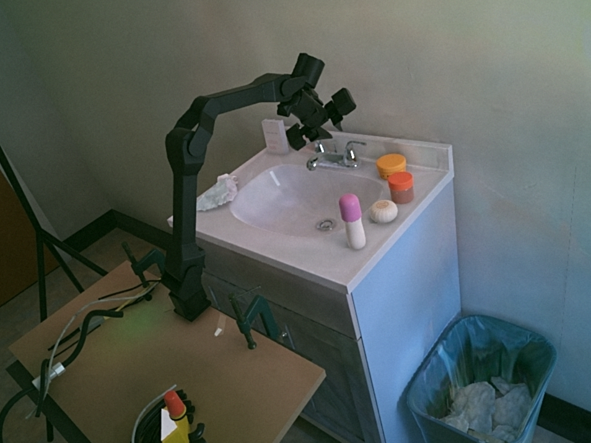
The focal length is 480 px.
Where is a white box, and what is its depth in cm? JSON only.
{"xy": [274, 136], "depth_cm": 145.8}
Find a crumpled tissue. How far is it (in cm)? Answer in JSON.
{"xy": [223, 194], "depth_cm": 131.5}
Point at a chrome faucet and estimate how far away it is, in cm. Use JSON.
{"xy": [325, 158], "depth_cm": 126.9}
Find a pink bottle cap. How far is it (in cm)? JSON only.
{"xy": [349, 201], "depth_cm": 94.7}
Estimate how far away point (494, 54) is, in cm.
96.1
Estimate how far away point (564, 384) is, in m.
1.33
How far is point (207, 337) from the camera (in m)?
0.99
